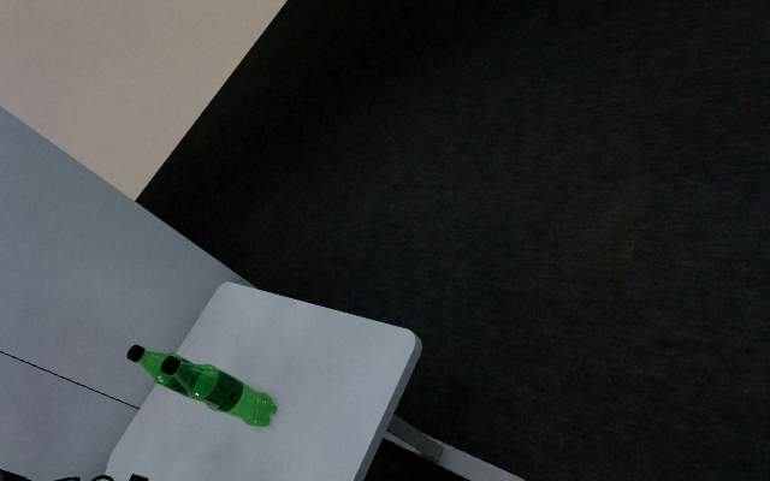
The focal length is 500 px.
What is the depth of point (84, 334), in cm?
114.2
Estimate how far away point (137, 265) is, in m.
1.22
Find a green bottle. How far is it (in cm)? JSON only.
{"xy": [237, 396], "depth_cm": 90.7}
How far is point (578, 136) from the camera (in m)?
2.00
